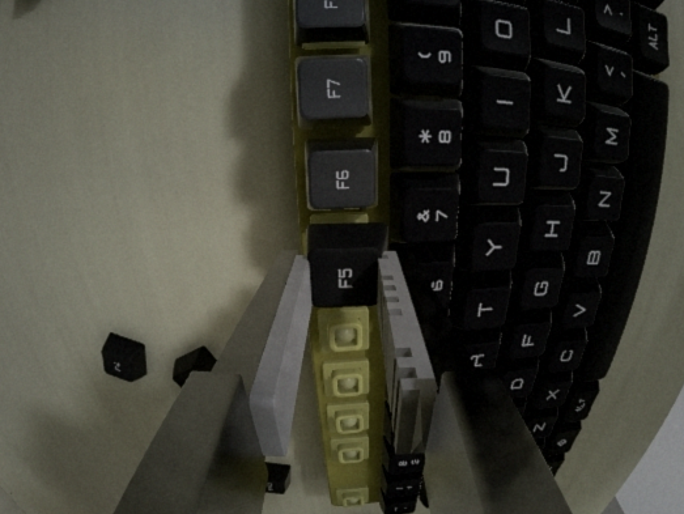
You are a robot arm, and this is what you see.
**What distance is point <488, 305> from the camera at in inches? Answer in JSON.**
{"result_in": 3.9}

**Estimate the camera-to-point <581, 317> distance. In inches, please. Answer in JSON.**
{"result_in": 4.0}

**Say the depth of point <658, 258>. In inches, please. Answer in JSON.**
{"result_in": 4.6}

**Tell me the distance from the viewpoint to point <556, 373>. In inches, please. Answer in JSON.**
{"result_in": 4.6}

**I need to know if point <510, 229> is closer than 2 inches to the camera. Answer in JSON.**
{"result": false}

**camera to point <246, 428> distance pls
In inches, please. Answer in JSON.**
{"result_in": 1.4}

